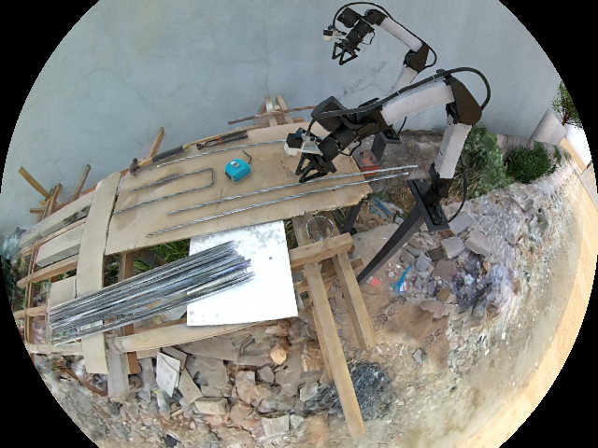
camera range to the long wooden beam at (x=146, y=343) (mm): 398
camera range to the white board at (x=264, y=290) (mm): 486
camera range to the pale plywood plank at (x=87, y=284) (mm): 451
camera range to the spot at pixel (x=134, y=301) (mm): 441
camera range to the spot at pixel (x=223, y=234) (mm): 580
